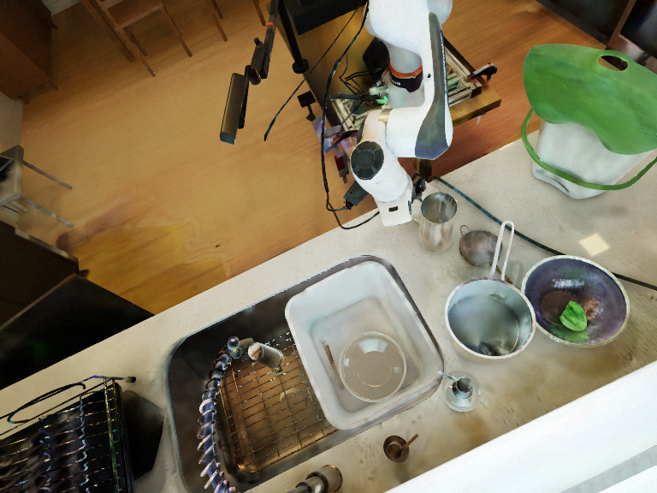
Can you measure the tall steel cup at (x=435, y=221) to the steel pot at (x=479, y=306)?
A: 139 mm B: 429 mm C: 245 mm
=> C
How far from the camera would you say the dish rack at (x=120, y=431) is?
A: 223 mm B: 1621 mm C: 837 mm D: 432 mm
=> C
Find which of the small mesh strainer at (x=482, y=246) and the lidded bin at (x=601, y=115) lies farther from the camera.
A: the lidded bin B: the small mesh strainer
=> B
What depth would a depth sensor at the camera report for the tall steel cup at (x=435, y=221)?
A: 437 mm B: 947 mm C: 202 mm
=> B
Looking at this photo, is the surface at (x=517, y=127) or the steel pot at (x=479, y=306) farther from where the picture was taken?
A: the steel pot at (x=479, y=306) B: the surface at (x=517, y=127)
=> B
